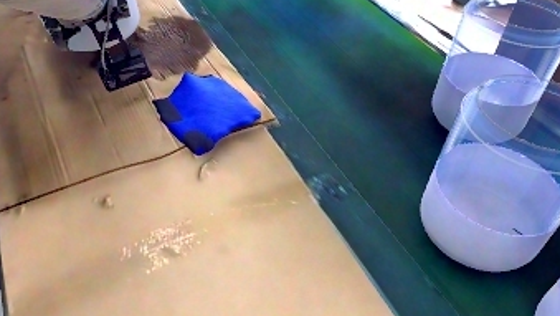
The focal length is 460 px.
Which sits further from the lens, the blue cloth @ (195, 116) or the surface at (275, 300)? the blue cloth @ (195, 116)
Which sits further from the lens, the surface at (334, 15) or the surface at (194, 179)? the surface at (334, 15)
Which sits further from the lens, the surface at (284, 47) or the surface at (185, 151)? the surface at (284, 47)
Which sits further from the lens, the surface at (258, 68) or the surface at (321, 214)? the surface at (258, 68)
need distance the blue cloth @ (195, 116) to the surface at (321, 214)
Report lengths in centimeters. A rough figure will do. approximately 24 centimetres
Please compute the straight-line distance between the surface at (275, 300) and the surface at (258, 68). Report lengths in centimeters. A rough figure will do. approximately 47 centimetres
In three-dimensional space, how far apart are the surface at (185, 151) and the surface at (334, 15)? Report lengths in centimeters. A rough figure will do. approximately 53 centimetres
